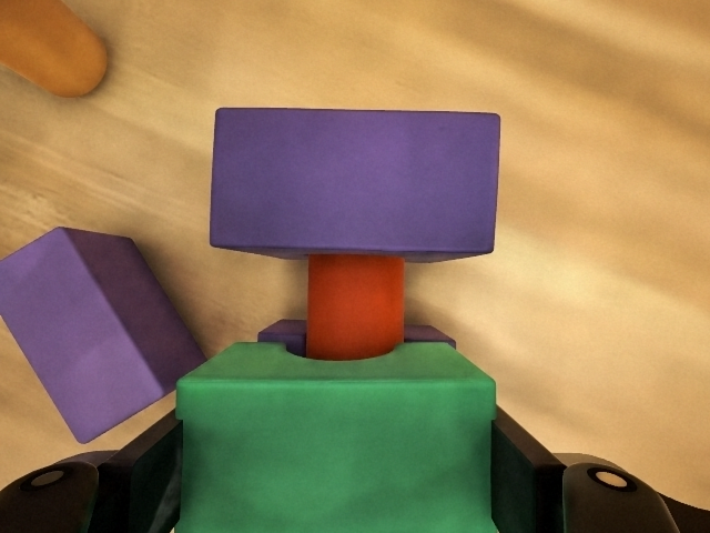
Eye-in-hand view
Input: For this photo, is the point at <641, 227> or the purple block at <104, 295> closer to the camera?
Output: the purple block at <104, 295>
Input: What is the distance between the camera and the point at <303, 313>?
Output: 15.7 cm
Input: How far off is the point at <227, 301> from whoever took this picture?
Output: 15.8 cm
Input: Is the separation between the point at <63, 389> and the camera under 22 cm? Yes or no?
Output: yes
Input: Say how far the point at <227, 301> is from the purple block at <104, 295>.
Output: 5.0 cm
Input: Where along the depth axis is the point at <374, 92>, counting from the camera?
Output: 16.0 cm
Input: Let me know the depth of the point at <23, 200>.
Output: 15.9 cm
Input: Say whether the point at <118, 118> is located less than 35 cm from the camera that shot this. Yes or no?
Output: yes
